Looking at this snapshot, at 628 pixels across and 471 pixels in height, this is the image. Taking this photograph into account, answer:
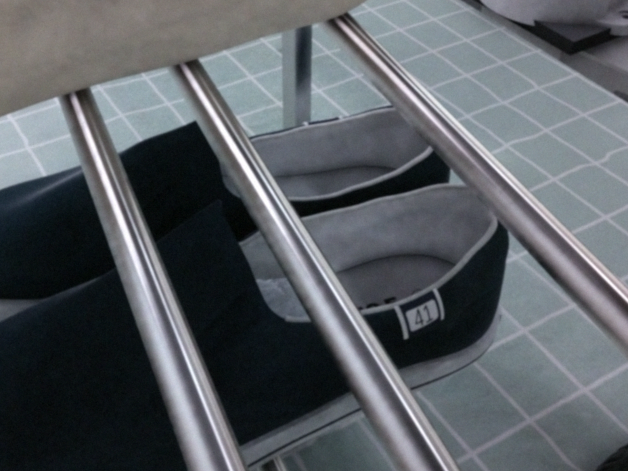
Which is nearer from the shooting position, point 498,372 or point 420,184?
point 420,184

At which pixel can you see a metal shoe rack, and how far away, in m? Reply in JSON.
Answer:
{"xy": [298, 250], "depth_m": 0.190}

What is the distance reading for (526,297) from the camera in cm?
47.5

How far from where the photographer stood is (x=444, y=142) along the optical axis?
22.8 centimetres

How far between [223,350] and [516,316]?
0.800 feet

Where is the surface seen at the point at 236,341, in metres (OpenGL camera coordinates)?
(-0.028, -0.038, -0.276)

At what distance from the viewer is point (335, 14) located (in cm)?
27.2

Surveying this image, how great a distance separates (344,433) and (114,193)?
239 mm

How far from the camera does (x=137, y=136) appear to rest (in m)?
0.591

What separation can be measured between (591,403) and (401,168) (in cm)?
18.0

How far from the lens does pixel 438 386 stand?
1.400 ft

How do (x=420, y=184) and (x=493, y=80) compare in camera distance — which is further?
(x=493, y=80)

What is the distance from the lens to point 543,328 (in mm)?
458

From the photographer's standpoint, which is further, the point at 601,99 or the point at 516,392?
the point at 601,99

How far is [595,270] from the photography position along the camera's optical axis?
187 mm

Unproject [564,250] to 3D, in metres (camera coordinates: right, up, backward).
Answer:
(0.061, -0.004, -0.193)

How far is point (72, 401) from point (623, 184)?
433mm

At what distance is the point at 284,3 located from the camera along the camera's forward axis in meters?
0.257
